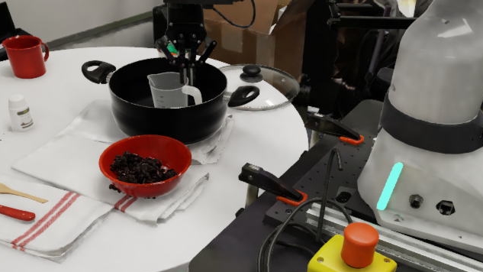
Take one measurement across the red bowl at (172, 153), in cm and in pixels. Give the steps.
Real size ≈ 15.4 cm
Opposite edges: (99, 166), (189, 166)
Size in the image = 189 − 99 = 90 px
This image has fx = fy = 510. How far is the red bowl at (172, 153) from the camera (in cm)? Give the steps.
Depth = focal length × real size ÷ size in the image = 510 × 15.4 ÷ 90 = 87.3 cm
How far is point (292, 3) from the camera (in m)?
1.391
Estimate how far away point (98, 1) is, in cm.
192.8
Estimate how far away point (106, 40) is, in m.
2.042
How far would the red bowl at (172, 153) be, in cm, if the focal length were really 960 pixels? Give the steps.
Depth = focal length × real size ÷ size in the image = 960 × 15.4 ÷ 90 = 164.3 cm
